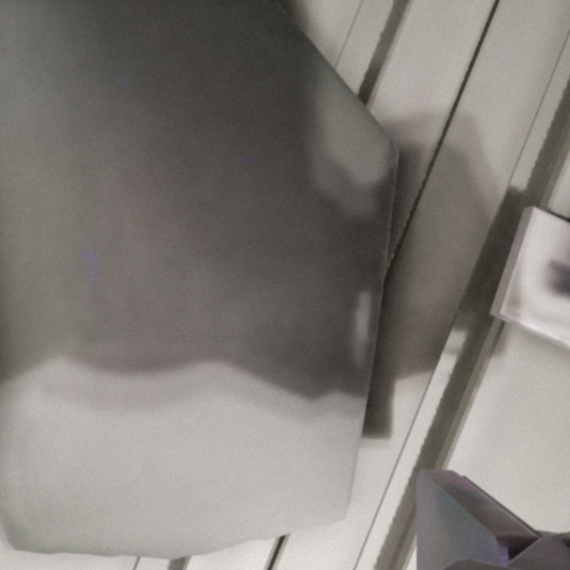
sideways and vertical correction to aim the gripper at the grey faceted block?
Roughly 0.3 cm to the left and 3.6 cm up.
To center the gripper on the spot at [105, 397], go left or right?
Going by the photo, left.
Relative to my fingertips, how far to the side is the spot at [565, 133]?
It comes to 9.1 cm to the right.
Could you work out the full three-part move from my fingertips to the spot at [375, 457]?
4.4 cm to the right, 0.4 cm up and 2.7 cm forward, gripper frame.
